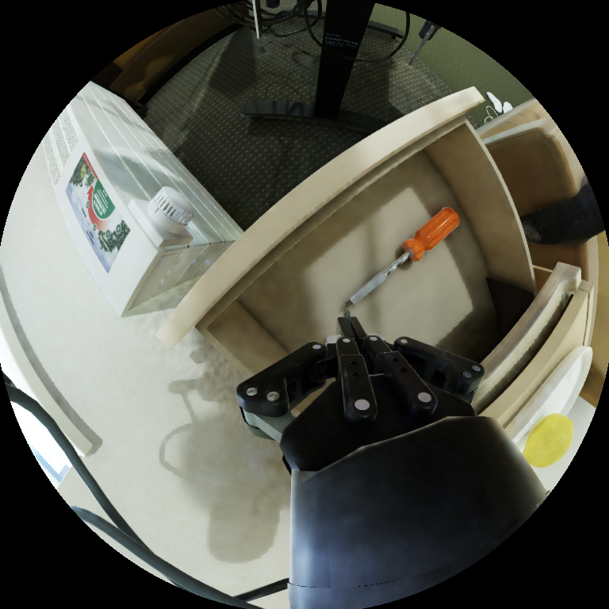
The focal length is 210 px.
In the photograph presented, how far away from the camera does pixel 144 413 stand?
17.1cm

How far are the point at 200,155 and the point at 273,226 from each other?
846 mm

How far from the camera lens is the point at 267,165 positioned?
2.186 ft

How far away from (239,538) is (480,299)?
0.469 m

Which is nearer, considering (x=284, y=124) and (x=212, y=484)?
(x=212, y=484)

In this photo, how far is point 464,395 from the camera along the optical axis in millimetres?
78

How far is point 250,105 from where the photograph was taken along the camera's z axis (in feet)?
1.728

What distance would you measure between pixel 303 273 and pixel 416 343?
0.162 m

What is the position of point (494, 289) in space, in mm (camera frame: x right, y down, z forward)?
(299, -24, 242)

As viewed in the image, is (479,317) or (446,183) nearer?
(446,183)

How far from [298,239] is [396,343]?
9.7 cm

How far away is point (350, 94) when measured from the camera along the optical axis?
0.561 m

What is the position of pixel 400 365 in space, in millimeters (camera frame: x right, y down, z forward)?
(44, 28, 89)

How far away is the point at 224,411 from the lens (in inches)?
10.96

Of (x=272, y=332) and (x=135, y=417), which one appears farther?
(x=272, y=332)

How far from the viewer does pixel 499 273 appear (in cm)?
22.4

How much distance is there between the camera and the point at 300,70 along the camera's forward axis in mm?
513
